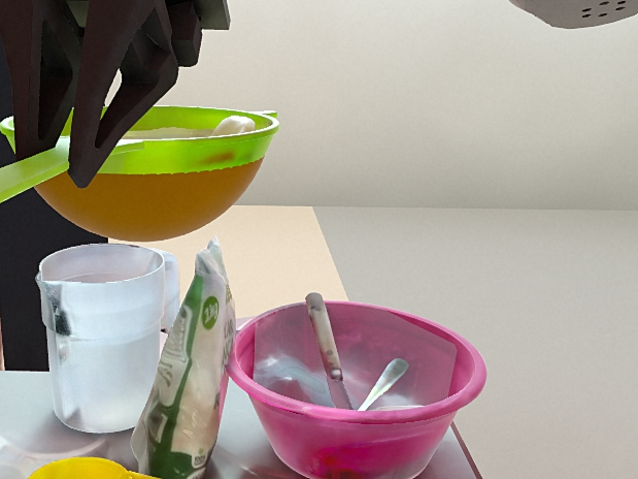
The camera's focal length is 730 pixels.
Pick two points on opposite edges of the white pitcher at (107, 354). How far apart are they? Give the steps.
Physical size ≈ 19.5 cm
Edge pixels: (107, 243), (107, 432)
Apparent size = 432 − 243 = 189 px
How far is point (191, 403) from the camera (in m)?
0.631
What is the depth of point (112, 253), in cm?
79.8
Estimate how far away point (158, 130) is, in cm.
45.1
